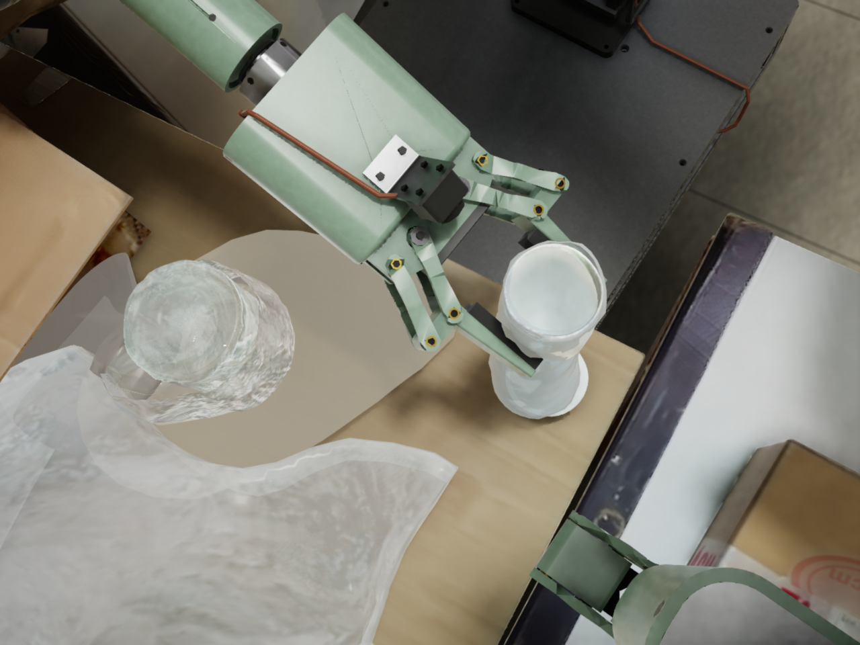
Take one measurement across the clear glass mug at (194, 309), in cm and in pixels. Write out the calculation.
Physical size ≈ 8.9 cm
Edge pixels: (171, 386), (209, 264)
Size in the image = √((209 − 171)² + (386 − 264)²) = 128 px
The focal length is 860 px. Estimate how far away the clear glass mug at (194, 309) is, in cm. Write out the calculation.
Depth = focal length × physical size ÷ size in the image = 860 × 8.9 ÷ 128 = 59.8 cm
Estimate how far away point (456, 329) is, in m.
0.48
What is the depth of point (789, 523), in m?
0.54
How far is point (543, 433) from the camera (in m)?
0.65
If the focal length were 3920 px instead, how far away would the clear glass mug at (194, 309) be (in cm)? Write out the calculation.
Depth = focal length × physical size ÷ size in the image = 3920 × 8.9 ÷ 128 = 272.6 cm
